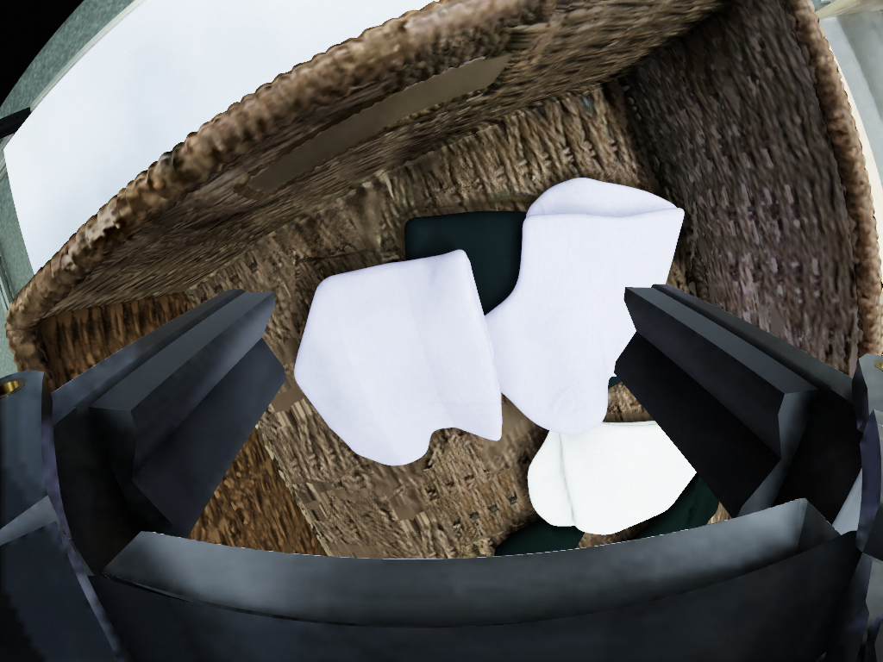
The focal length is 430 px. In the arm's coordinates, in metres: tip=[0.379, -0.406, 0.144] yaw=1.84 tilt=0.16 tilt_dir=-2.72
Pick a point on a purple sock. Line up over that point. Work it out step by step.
Purple sock: at (381, 366)
Going straight down, the gripper lands at: (447, 292)
Error right in the picture: about -0.027 m
Error up in the picture: about -0.031 m
Picture right, in the arm's axes = (cos(yaw), sin(yaw)) = (cos(1.84), sin(1.84)) = (-0.266, 0.964)
Picture up, in the arm's axes = (-sin(yaw), cos(yaw)) = (-0.964, -0.266)
Move = error right * picture right + error up * picture up = -0.027 * (-0.266, 0.964) + (-0.031) * (-0.964, -0.266) = (0.037, -0.018) m
New position = tip + move = (0.379, -0.406) + (0.037, -0.018) = (0.416, -0.424) m
Distance to move = sqrt(0.037^2 + (-0.018)^2) = 0.041 m
Already lined up (within 0.02 m)? 0.041 >= 0.02, so no
